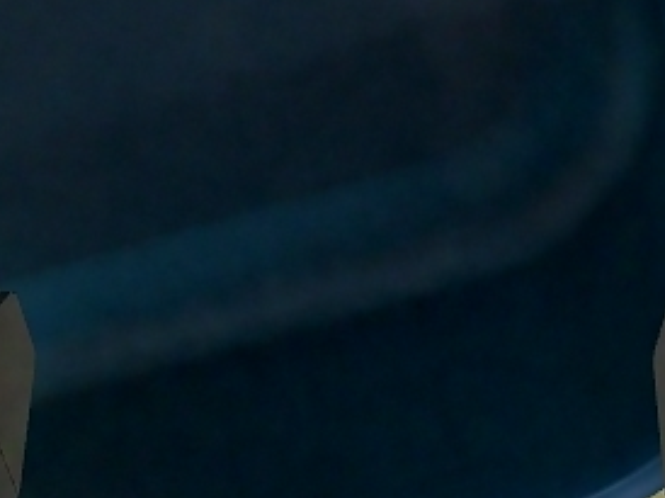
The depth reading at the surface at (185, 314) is 269 millimeters.
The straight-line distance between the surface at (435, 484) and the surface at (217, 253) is 60 millimeters.
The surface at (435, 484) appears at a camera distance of 227 millimeters.
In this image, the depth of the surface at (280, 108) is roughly 250 millimeters.
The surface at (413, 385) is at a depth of 244 millimeters.
